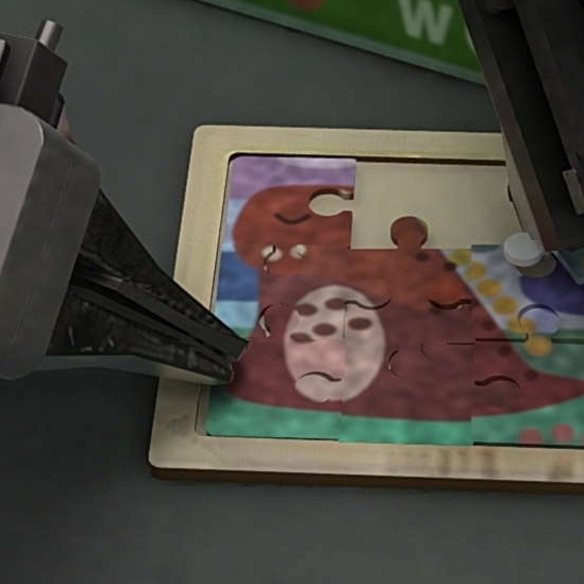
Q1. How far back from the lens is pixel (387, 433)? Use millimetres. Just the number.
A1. 590

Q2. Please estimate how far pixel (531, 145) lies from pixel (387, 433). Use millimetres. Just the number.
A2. 82

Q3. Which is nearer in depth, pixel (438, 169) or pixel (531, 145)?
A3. pixel (531, 145)

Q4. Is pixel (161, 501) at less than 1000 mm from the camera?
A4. Yes

